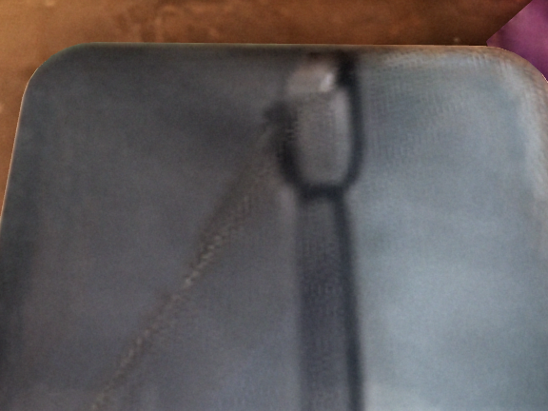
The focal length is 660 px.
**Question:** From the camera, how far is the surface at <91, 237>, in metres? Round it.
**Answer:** Close to 0.08 m.

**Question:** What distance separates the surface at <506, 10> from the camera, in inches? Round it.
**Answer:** The depth is 5 in.

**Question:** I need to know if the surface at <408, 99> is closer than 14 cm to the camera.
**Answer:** yep

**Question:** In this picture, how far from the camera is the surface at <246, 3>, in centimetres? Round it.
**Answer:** The surface at <246, 3> sits about 13 cm away.

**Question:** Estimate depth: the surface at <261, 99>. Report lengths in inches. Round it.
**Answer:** 3 in or so.

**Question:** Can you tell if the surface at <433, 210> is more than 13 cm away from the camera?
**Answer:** nope

